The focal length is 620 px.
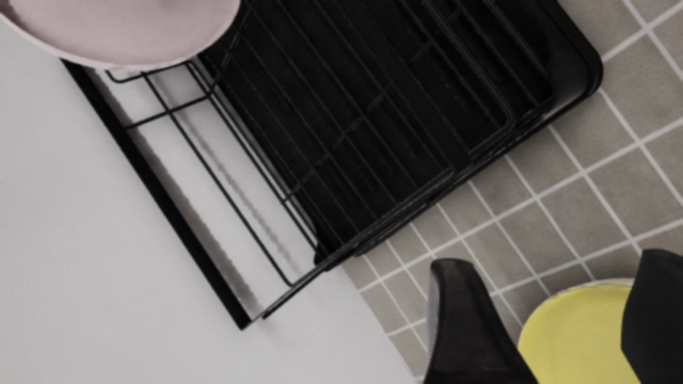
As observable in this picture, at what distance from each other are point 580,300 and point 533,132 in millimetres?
114

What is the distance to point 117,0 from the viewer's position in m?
0.434

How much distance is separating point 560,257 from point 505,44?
0.475 ft

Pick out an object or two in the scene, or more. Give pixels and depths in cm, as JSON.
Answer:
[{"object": "black dish rack", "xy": [361, 18], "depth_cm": 26.4}]

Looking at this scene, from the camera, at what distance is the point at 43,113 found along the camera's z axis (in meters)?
0.502

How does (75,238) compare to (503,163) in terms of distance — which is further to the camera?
(75,238)

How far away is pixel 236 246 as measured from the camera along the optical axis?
0.542 meters

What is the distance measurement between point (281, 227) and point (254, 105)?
0.376ft

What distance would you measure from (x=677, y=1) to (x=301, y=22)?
256 millimetres

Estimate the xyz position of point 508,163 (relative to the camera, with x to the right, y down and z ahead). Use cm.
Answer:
(10.7, -1.8, 39.6)

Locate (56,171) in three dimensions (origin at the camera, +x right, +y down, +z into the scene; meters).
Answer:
(-0.227, -0.017, 0.490)

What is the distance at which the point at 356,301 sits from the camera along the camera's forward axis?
1.905 ft

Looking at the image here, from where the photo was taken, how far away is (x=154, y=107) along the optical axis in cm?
55.2

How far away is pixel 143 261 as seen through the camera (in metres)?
0.498

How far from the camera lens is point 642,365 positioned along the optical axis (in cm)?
11.8

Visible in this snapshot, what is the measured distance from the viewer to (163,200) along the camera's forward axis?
0.500 meters

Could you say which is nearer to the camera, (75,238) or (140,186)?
(75,238)
